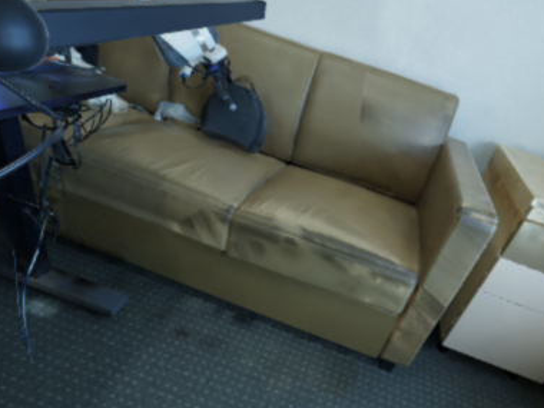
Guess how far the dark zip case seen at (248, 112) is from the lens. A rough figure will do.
About 132 cm.
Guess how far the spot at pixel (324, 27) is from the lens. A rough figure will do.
About 140 cm.
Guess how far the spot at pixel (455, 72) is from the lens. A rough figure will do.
About 127 cm.
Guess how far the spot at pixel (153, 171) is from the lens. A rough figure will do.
About 114 cm.
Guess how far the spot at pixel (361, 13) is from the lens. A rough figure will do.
About 132 cm.
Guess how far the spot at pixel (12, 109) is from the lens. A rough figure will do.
About 69 cm.
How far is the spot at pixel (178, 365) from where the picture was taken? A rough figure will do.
About 112 cm.
